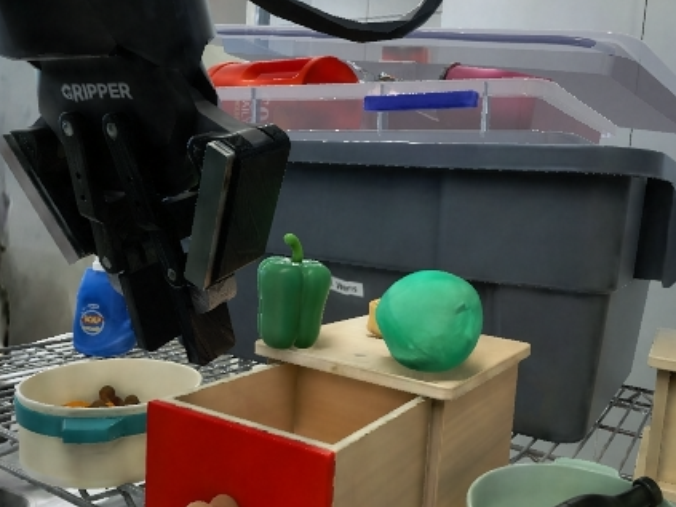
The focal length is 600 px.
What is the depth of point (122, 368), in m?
0.507
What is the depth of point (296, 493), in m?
0.270
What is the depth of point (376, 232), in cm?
58.4
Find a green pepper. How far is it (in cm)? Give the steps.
Pixel: (278, 277)
Endpoints: (294, 235), (294, 346)
Size in pixels = 346 − 235 = 111 px
Physical size ≈ 7.3 cm
Depth = focal length × physical size / size in pixels = 600 × 7.3 / 111 = 39.5 cm
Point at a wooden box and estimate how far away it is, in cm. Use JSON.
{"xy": [227, 495], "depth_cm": 28.9}
